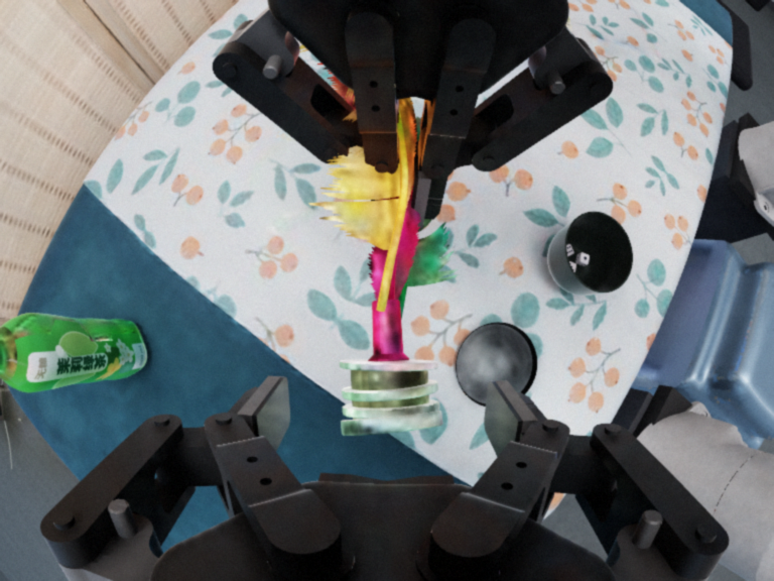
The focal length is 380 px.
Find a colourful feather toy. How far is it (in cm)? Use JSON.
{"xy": [395, 264], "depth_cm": 15.1}
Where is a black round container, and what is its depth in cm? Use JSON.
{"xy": [611, 263], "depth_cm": 34.7}
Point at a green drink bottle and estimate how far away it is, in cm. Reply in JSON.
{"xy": [27, 362], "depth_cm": 19.3}
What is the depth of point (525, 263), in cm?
38.0
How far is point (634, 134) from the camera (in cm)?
39.9
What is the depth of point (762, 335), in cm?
34.4
